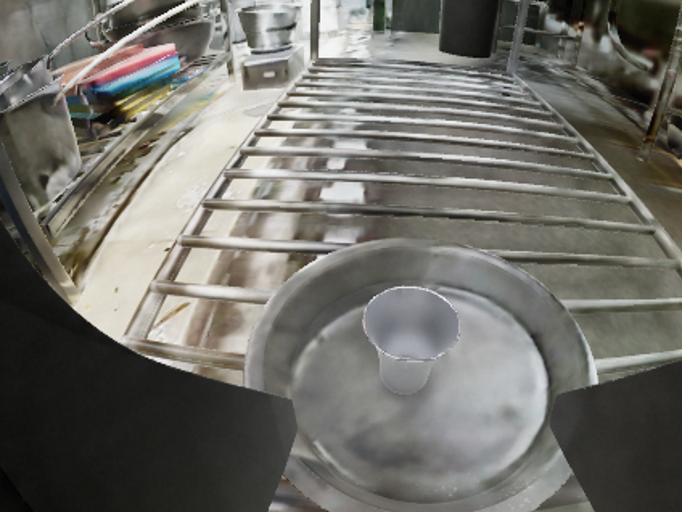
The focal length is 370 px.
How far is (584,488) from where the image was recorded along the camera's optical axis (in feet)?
0.205

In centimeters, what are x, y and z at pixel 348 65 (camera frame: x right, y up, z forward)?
(0.7, 59.5, 106.1)

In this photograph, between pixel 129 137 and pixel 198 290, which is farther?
pixel 129 137

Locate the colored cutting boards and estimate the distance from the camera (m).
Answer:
[139, 107], 0.779 m

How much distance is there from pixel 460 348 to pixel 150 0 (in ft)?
3.807

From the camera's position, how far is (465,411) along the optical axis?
0.822 feet

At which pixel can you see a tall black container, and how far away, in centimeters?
(475, 26), 154.6 centimeters

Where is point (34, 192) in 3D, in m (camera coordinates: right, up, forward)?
(-0.494, 0.093, 0.449)

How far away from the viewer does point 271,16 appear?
1130 mm

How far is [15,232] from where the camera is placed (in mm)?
428

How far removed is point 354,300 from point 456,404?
13.4 centimetres

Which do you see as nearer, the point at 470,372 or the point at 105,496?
the point at 105,496

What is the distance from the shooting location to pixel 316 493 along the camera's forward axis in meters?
0.184

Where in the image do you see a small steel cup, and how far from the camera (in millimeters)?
(427, 316), 258 millimeters

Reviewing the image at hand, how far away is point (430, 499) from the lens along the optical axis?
0.661ft

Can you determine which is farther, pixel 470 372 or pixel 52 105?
pixel 52 105

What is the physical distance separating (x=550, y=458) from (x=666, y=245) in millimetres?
418

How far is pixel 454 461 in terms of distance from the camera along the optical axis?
22.2 cm

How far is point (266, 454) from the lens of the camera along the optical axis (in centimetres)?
7.5

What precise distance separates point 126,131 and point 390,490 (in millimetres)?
820
